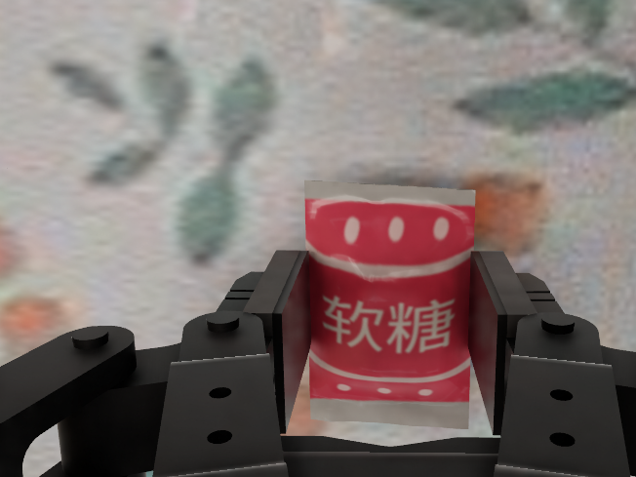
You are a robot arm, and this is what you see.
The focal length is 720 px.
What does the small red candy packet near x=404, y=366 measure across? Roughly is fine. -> About 3 centimeters
